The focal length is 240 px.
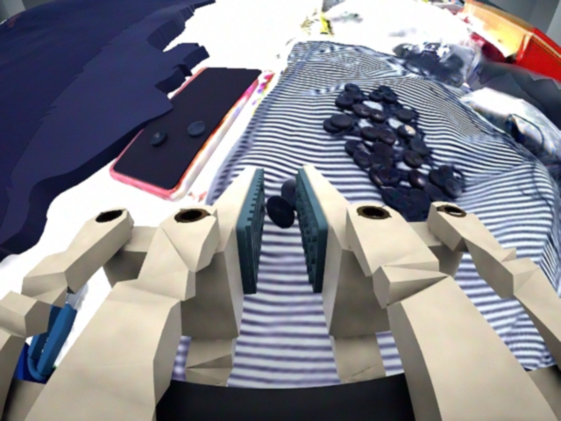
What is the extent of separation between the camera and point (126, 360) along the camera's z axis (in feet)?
0.045

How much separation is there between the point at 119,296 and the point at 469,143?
219 millimetres

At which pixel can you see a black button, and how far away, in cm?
(284, 212), 10.3 cm

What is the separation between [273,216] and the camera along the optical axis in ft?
0.331

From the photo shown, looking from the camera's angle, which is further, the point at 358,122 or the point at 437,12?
the point at 437,12

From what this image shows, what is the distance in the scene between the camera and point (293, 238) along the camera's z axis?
0.120 m

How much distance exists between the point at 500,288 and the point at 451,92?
260 millimetres

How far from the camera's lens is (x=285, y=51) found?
0.826 ft

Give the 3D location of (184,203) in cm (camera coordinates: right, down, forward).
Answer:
(-6.1, -0.4, 14.7)

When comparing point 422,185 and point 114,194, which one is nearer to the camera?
point 422,185

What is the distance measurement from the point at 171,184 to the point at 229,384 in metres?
0.117

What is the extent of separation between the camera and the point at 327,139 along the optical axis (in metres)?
0.161

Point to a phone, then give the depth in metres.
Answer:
(147, 173), 0.147 metres

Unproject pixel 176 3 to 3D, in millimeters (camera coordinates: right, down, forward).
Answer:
(-250, -499, 397)

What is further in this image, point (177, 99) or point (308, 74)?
point (308, 74)

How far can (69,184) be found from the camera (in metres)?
0.153

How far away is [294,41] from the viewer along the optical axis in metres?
0.269

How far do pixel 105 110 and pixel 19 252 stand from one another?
0.507ft

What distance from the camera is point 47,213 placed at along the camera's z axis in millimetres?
145

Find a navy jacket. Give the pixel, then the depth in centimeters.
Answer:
(92,117), 16.6 centimeters
